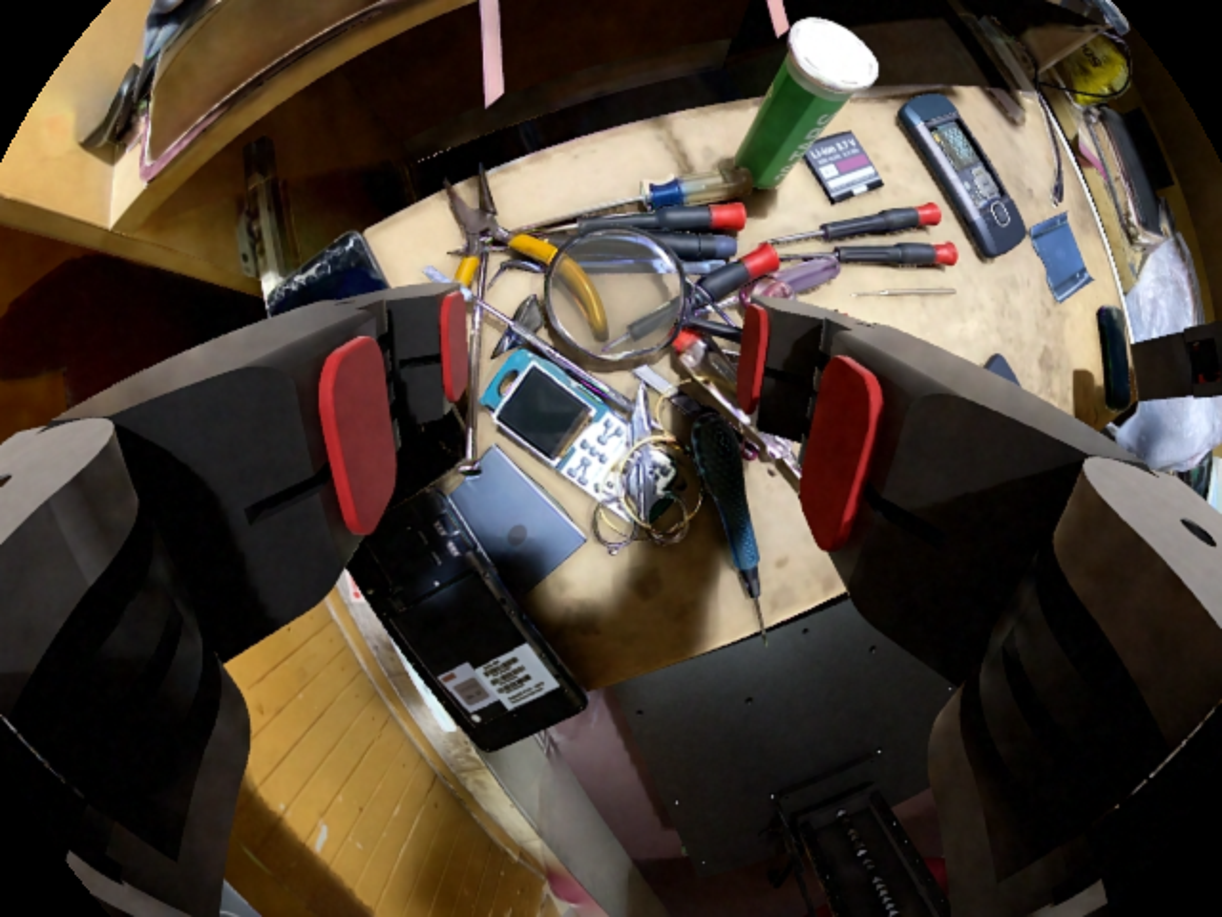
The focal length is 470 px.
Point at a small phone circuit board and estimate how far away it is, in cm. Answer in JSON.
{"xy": [554, 423], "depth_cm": 21.7}
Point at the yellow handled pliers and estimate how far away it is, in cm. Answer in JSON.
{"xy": [484, 220], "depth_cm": 20.4}
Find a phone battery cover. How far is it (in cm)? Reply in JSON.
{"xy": [516, 551], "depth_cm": 23.3}
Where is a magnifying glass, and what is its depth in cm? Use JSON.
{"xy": [636, 289], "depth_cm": 20.0}
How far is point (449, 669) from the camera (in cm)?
21.7
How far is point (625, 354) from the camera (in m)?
0.207
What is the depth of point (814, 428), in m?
0.091
